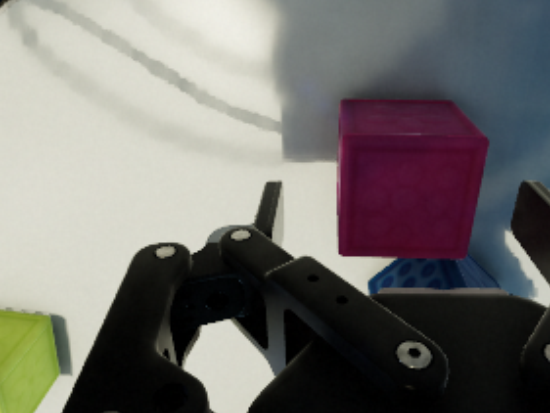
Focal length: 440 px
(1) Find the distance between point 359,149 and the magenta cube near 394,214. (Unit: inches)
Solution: 1.2 in
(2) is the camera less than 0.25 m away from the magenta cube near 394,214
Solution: yes
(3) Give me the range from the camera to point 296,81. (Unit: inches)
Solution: 7.9 in
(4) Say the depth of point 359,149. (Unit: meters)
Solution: 0.156 m
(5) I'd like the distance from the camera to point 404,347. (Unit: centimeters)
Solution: 7.4 cm
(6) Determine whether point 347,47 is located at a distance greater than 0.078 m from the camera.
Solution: yes
